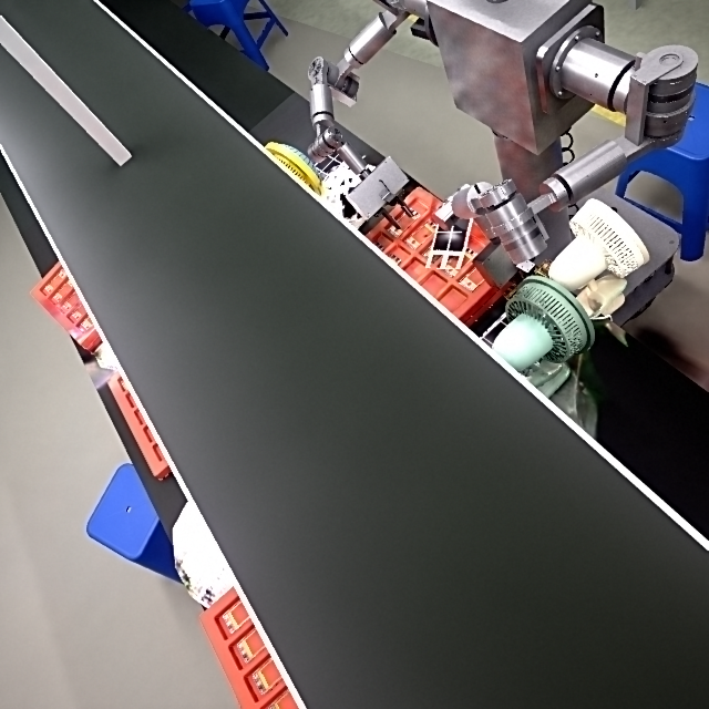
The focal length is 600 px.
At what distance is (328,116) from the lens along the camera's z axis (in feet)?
5.25

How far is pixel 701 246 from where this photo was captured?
7.088 feet

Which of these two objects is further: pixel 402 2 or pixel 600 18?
pixel 402 2

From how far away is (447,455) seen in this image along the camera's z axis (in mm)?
920

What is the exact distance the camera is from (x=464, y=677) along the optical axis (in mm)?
780

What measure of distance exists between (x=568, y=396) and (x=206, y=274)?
859mm

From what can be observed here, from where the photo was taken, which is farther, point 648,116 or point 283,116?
point 283,116

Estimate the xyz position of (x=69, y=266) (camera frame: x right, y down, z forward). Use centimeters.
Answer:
(-70.0, -21.6, 148.3)

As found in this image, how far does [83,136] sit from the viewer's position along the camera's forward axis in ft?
5.69

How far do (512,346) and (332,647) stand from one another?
672 mm

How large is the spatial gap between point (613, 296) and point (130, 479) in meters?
1.67

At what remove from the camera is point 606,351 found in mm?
1407

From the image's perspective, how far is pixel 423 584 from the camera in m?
0.85

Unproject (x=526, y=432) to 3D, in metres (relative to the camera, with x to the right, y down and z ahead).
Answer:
(0.254, 0.115, 0.891)

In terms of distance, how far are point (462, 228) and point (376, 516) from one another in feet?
3.15

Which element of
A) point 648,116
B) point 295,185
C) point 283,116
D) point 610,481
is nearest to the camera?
point 610,481

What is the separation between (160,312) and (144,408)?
22.0cm

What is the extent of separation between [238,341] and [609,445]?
2.696 feet

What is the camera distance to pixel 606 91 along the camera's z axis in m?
1.07

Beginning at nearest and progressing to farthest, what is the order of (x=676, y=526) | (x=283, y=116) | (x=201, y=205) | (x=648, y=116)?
(x=676, y=526), (x=648, y=116), (x=201, y=205), (x=283, y=116)

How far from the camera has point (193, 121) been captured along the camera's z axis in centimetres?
156.5

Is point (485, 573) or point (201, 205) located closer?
point (485, 573)

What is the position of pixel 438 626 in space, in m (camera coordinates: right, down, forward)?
(0.113, 0.368, 0.818)
